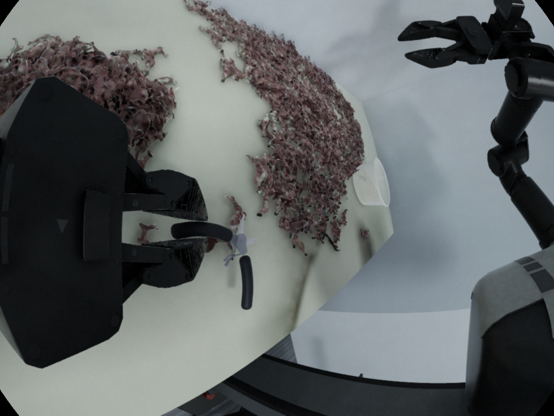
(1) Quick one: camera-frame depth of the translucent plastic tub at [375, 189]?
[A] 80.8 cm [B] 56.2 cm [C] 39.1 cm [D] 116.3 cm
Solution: B
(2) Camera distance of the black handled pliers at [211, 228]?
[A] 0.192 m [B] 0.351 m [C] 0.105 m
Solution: A
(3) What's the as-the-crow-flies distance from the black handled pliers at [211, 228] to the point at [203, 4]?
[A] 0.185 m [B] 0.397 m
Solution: B
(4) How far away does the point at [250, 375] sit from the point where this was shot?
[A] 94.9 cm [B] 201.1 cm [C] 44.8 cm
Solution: C
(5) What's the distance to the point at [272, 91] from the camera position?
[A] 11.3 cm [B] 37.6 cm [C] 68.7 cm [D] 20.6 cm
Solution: B
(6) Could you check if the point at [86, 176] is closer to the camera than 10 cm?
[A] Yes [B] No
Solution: A
